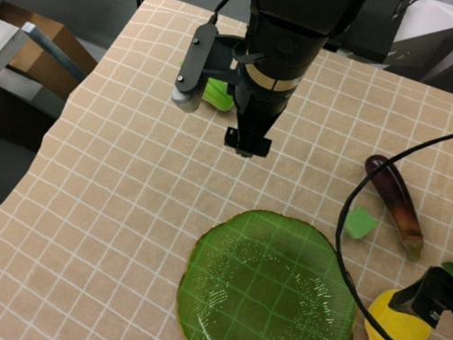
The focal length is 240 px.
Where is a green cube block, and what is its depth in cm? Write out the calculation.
Pixel: (365, 221)
Endpoints: (346, 232), (369, 213)
Apparent span = √((369 - 346)² + (232 - 213)²) = 30 px
True span ≈ 4.5 cm
Distance from the camera = focal length · true span / apparent span = 240 · 4.5 / 30 = 36.0 cm
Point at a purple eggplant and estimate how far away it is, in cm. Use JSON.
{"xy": [406, 222], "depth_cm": 35.8}
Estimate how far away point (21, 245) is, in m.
0.419
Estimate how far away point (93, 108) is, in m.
0.483
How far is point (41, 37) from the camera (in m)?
0.643
